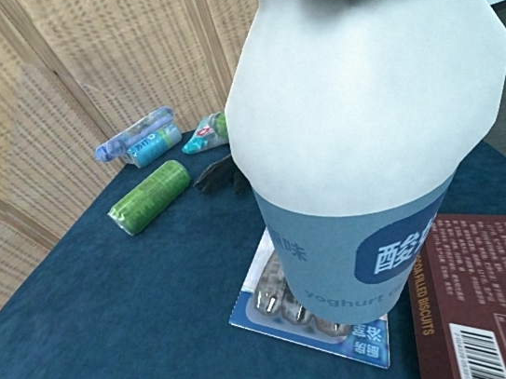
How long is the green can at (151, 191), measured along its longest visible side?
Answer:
0.14 meters
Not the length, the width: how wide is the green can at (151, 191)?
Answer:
0.05 meters
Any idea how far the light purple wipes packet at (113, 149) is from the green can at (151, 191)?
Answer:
0.24 meters
